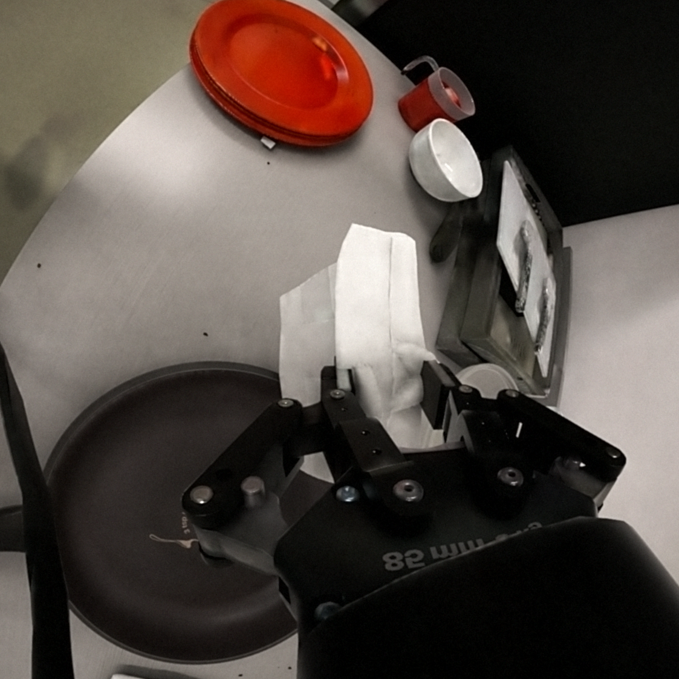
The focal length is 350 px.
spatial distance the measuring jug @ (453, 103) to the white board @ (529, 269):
274 mm.
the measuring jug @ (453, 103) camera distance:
411 mm.
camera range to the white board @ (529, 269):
447 mm.
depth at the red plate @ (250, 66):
309 mm.
